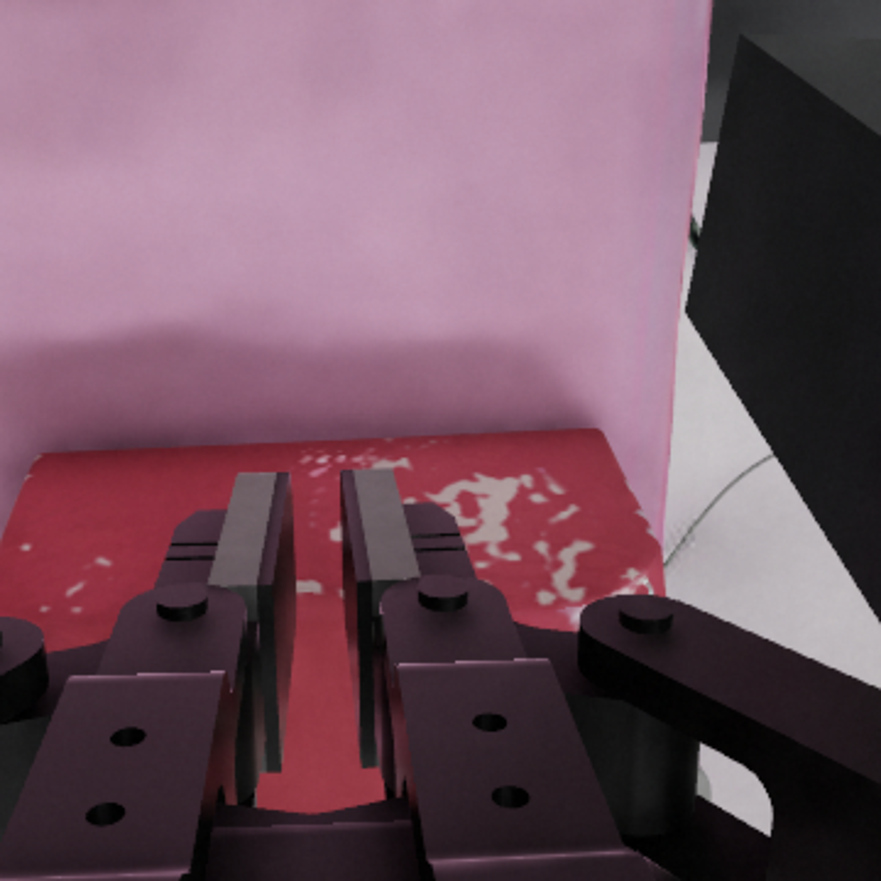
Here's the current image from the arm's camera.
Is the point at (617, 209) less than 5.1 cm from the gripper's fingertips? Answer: no
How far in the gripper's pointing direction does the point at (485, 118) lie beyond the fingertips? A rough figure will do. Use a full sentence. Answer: For the fingertips to be even with the point at (485, 118), the arm must advance 7 cm.
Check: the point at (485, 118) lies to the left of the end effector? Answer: no
